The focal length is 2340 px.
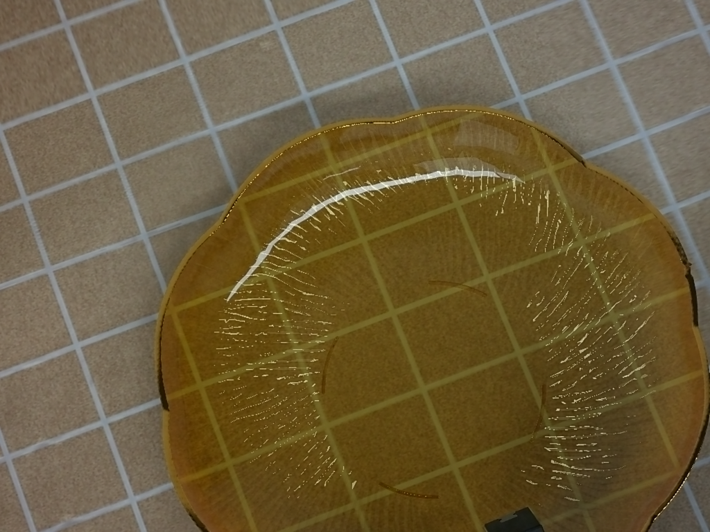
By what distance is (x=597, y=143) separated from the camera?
1.115 m

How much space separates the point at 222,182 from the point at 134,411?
11.8 cm

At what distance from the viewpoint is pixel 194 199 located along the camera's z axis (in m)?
1.113

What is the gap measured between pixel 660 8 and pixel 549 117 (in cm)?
7.8

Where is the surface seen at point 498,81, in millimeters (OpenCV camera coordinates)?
(69, -89, 1126)

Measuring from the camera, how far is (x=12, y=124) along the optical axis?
1129mm

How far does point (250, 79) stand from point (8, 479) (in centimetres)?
22.4

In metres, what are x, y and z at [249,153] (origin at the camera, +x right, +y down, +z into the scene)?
(-0.050, -0.054, 1.120)

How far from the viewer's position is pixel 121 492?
42.37 inches

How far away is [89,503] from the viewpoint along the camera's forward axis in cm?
107.5

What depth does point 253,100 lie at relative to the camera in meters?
1.128

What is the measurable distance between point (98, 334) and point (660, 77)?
0.966 ft

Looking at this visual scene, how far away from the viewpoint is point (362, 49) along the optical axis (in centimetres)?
113.3

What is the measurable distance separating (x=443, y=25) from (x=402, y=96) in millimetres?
41

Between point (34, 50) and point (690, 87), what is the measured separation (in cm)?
31.7

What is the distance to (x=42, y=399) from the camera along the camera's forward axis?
1.090 m

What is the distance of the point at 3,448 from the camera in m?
1.083

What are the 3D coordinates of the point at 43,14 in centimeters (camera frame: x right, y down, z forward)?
(-15.2, -12.3, 114.4)
